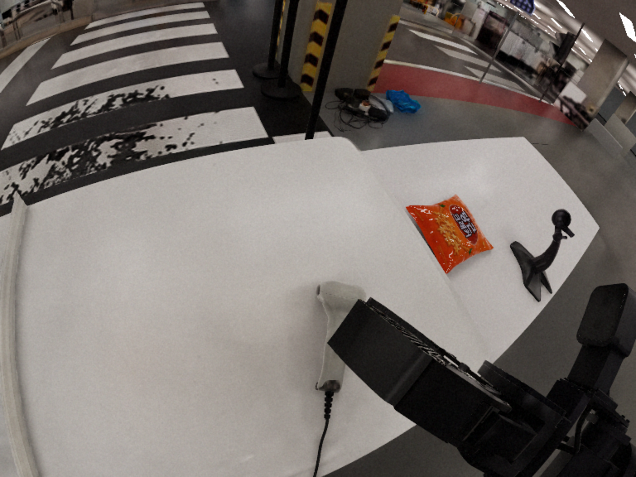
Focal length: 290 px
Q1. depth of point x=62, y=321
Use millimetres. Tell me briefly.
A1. Roughly 312mm from the viewpoint.

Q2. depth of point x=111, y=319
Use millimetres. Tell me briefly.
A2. Roughly 341mm from the viewpoint.

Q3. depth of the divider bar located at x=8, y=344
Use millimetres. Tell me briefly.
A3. Roughly 243mm from the viewpoint.

